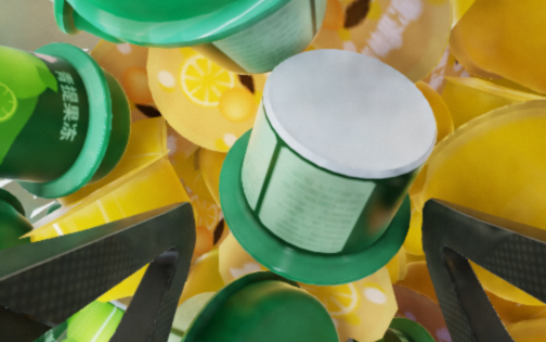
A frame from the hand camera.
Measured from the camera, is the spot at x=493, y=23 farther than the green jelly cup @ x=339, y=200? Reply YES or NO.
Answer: YES
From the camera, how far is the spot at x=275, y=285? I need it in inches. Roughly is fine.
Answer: 4 in
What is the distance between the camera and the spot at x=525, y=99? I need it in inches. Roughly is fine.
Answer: 4 in
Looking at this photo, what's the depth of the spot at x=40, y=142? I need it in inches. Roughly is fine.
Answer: 4 in
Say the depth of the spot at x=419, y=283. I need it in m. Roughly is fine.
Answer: 0.15 m
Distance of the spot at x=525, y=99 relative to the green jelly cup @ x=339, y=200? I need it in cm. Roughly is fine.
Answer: 9 cm
